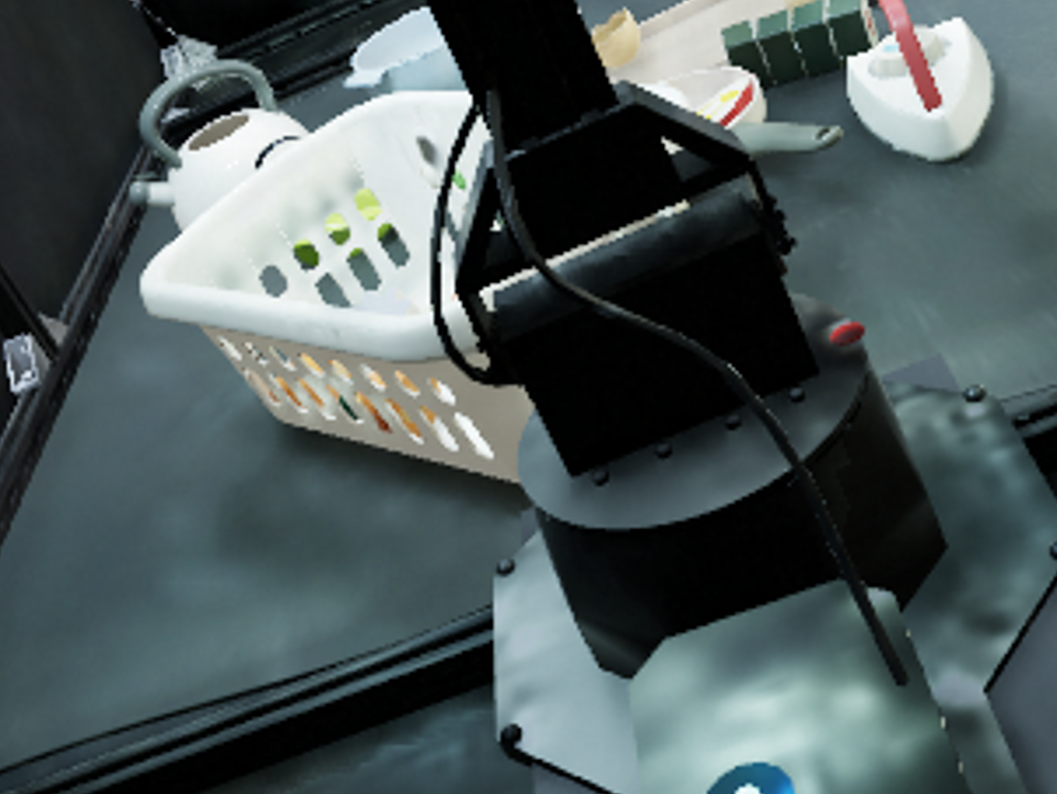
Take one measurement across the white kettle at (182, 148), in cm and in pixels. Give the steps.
Physical size ≈ 12.8 cm
Endpoints: (129, 189), (269, 84)
Size in pixels = √((269 − 129)² + (189 − 84)²) = 175 px
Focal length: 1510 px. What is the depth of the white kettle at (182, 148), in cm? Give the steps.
Depth = focal length × physical size / size in pixels = 1510 × 12.8 / 175 = 110.4 cm
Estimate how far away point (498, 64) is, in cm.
45.4
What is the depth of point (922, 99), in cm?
78.4
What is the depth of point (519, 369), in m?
0.476
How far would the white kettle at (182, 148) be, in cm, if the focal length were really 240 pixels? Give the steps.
Depth = focal length × physical size / size in pixels = 240 × 12.8 / 175 = 17.6 cm
